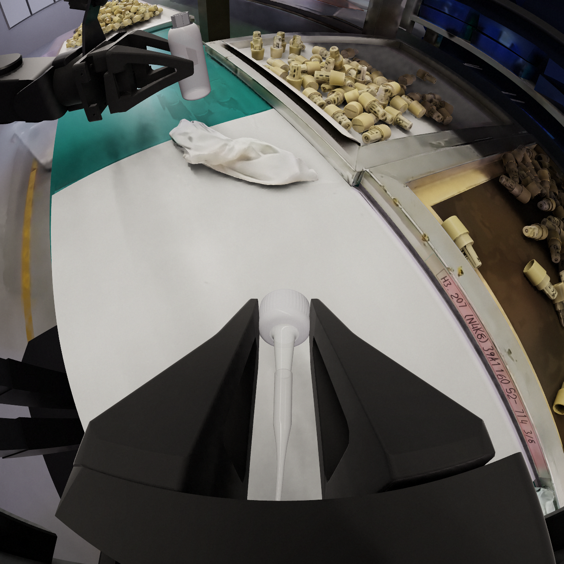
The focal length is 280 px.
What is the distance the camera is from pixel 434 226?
208 millimetres

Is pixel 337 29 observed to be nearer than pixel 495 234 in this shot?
No

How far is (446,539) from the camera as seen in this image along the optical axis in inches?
0.77

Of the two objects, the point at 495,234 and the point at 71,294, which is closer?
the point at 71,294

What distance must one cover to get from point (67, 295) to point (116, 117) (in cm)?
26.9

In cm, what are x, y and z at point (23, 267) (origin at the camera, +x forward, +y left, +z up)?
(96.0, 127.3, 7.3)

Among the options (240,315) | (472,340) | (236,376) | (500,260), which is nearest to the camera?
(236,376)

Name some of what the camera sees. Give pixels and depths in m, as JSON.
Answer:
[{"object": "beige component", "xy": [536, 269], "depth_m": 0.205}, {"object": "bottle", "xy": [184, 32], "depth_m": 0.160}, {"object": "white cloth", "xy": [238, 152], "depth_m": 0.231}]

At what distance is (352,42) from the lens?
17.88 inches

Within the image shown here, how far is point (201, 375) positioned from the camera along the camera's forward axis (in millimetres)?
50

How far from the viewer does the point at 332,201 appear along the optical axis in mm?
243

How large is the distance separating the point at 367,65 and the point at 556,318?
1.512ft

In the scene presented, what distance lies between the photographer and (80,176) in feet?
0.827

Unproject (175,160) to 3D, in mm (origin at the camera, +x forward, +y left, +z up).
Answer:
(259, 112, 127)

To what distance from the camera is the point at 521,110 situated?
19.95 inches

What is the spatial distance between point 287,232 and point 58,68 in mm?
287

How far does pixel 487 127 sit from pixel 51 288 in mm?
1499

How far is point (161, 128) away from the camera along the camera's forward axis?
0.931 feet
